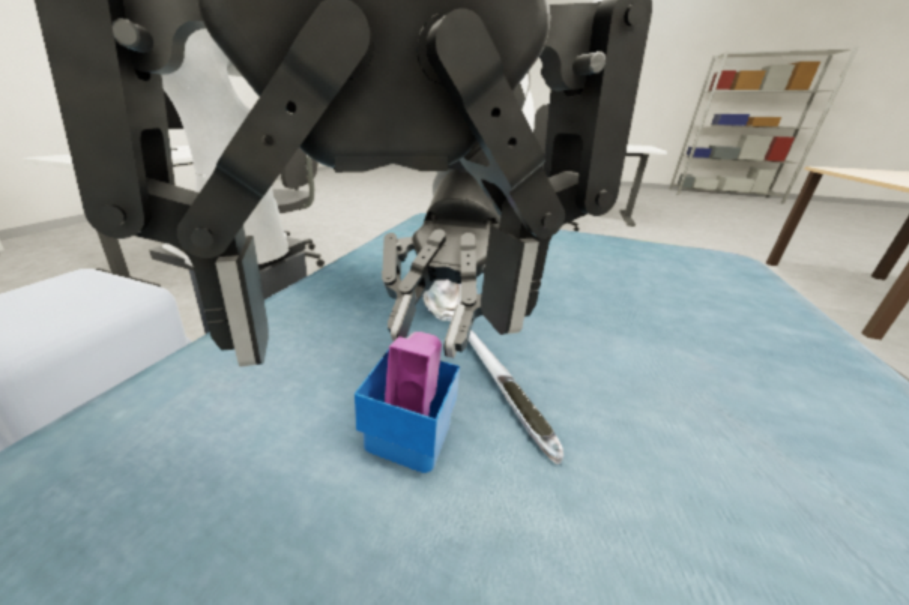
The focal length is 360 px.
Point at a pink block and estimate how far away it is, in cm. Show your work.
Pixel: (412, 376)
Edges: (387, 369), (436, 375)
Apparent size = sqrt((436 - 387)^2 + (375 - 369)^2) = 49 px
Actual size: about 3.8 cm
Distance from the camera = focal length * actual size / apparent size = 360 * 3.8 / 49 = 27.9 cm
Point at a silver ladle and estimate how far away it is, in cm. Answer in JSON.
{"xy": [541, 437], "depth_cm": 28.4}
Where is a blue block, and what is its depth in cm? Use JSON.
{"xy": [386, 430], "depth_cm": 25.7}
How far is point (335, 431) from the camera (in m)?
0.296
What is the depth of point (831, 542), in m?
0.225
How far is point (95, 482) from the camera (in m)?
0.252
